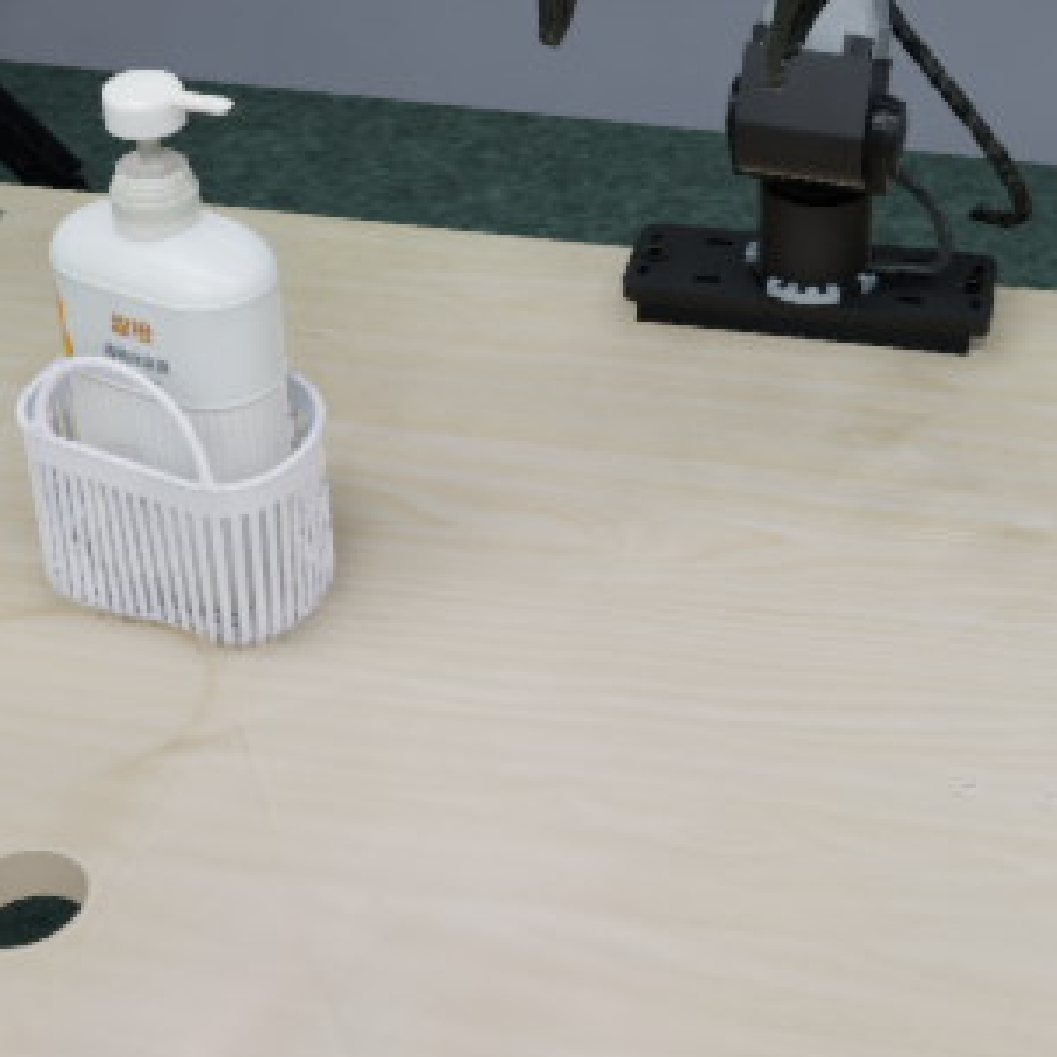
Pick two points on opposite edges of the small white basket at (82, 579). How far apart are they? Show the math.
Physical size ≈ 12.6 cm
Edges: (35, 500), (329, 500)
Apparent size = 329 - 35 = 294 px
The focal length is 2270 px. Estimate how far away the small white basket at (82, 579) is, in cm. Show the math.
Depth = focal length · physical size / apparent size = 2270 · 12.6 / 294 = 97.3 cm
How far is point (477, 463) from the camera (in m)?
1.114
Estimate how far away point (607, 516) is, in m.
1.083
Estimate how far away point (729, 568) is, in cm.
105.3
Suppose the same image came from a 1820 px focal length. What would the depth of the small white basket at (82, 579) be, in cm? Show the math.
Depth = focal length · physical size / apparent size = 1820 · 12.6 / 294 = 78.0 cm
